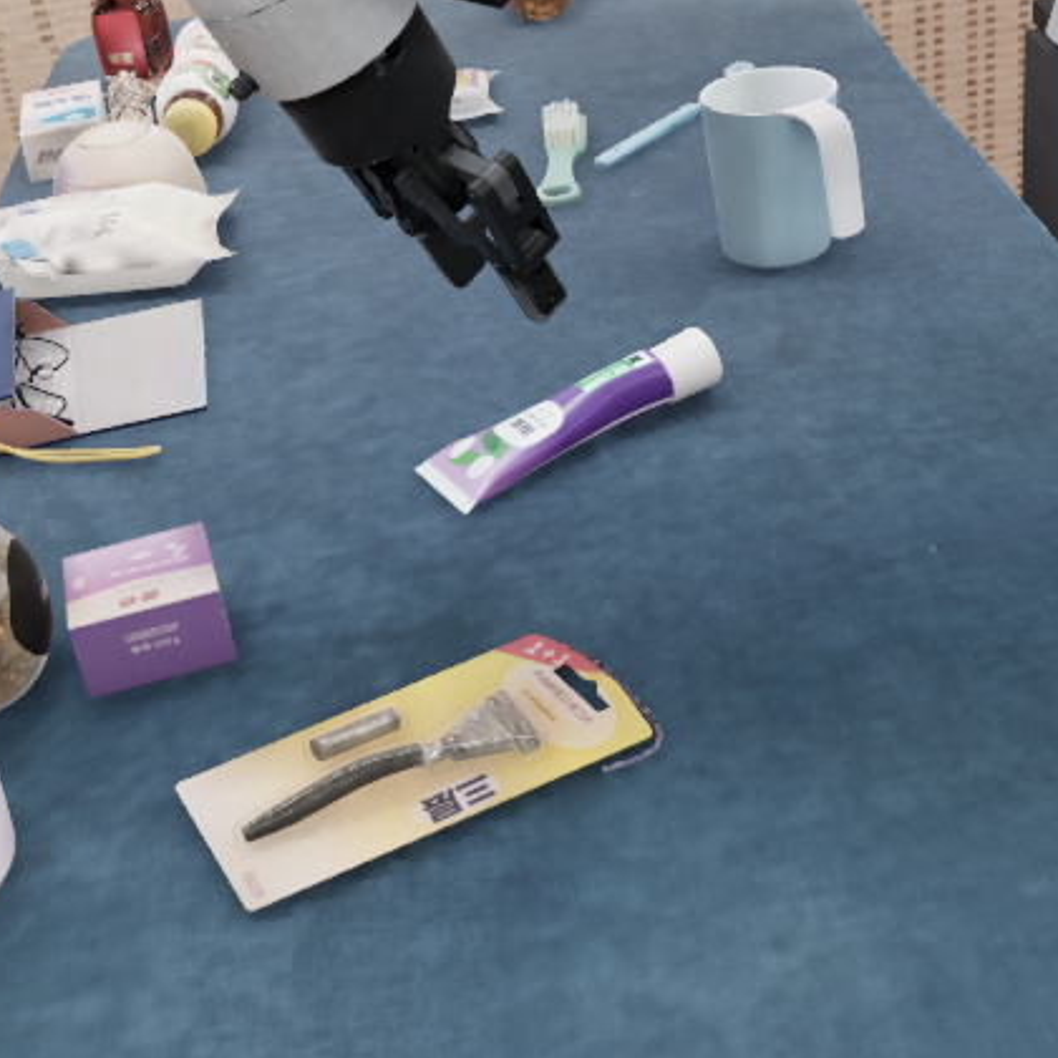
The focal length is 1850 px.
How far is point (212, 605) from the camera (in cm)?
83.1
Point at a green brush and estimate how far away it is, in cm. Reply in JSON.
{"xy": [557, 117], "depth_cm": 134.8}
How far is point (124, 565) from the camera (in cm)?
85.8
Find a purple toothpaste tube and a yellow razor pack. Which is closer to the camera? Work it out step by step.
Purple toothpaste tube: at (484, 452), depth ≈ 94.6 cm
Yellow razor pack: at (535, 731), depth ≈ 74.7 cm
Compare the depths: 74.7 < 94.6
Closer to the camera: yellow razor pack
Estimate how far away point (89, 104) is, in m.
1.476
